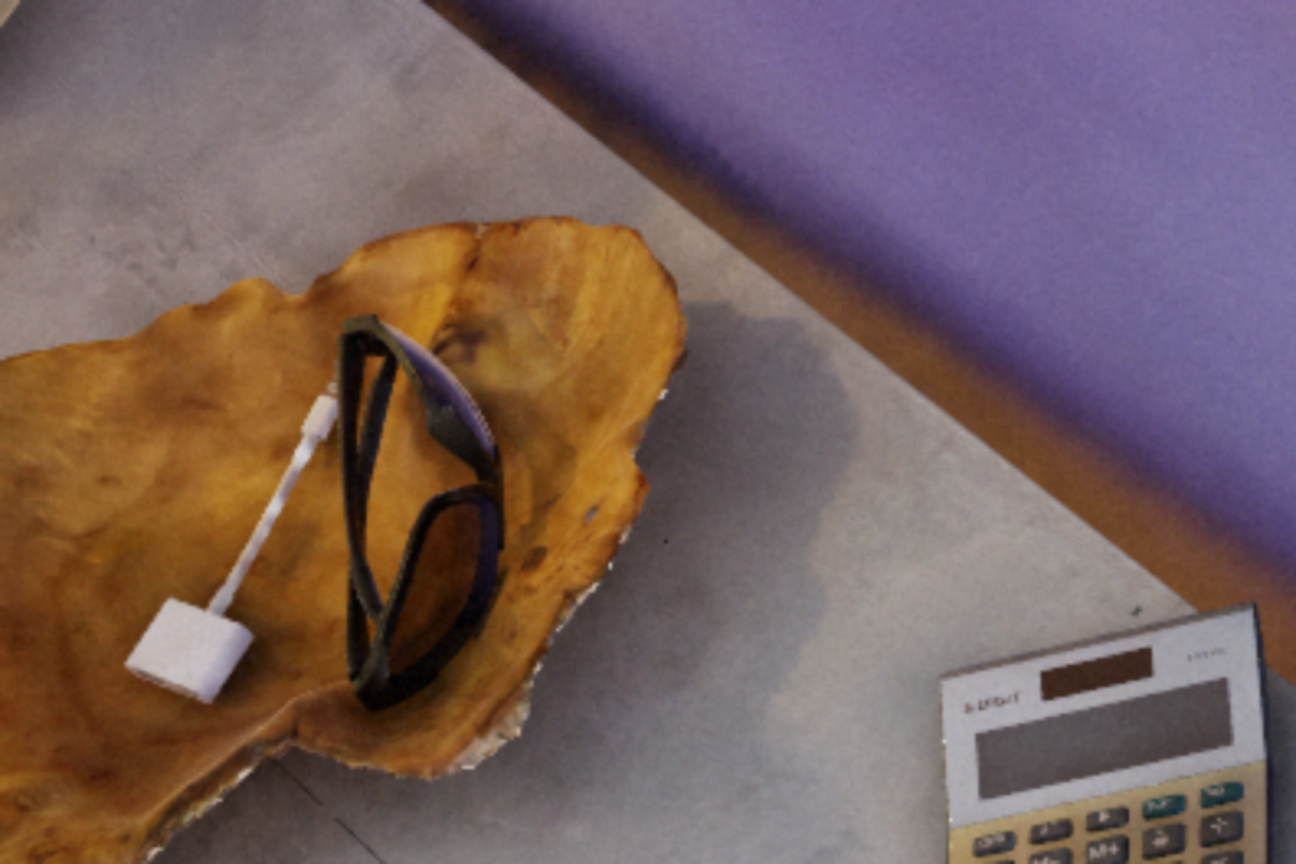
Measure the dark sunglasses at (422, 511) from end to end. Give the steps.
True size ≈ 10.9 cm
Edges: (416, 343), (430, 683)
Size in pixels = sqrt((430 - 416)^2 + (683 - 343)^2) = 340 px
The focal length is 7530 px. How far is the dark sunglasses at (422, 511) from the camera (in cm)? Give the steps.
Depth = focal length * true size / size in pixels = 7530 * 10.9 / 340 = 241.4 cm
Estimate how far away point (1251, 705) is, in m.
2.178
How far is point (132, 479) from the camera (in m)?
2.446
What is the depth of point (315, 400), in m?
2.426
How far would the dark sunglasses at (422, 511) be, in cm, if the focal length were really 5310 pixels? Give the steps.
Depth = focal length * true size / size in pixels = 5310 * 10.9 / 340 = 170.2 cm
